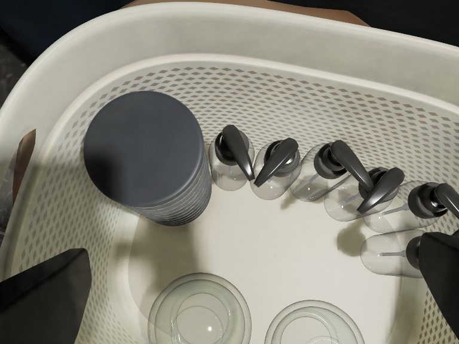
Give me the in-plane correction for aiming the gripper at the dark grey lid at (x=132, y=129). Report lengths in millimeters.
left 65 and up 0
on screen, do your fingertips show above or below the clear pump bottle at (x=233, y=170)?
below
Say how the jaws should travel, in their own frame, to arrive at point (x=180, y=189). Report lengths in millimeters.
left 34, down 34 and forward 153
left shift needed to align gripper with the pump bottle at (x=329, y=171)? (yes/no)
no
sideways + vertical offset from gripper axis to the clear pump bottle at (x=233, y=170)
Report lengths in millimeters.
right 3 and down 47
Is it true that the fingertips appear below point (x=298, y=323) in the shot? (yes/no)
no
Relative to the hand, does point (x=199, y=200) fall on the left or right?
left
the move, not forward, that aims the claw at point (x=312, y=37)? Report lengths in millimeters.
right 49 and up 57
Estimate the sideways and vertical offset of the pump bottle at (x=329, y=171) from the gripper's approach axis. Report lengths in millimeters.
right 76 and down 42
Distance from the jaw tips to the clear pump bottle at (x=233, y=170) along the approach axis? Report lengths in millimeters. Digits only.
235
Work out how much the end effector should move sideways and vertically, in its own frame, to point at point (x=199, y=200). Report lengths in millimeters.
left 26 and down 75
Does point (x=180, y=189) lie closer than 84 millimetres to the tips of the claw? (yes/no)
no
